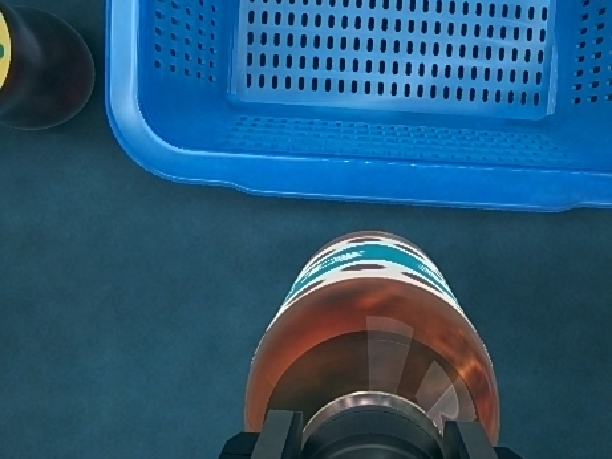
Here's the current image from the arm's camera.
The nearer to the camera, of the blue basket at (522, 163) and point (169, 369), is the blue basket at (522, 163).
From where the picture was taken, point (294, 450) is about 13.7 centimeters away.
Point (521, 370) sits 44.6 centimeters from the camera.
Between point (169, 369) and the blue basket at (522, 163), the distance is 24.5 centimeters.
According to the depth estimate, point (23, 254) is 45.9 centimeters from the camera.
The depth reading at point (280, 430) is 14.1 centimeters.
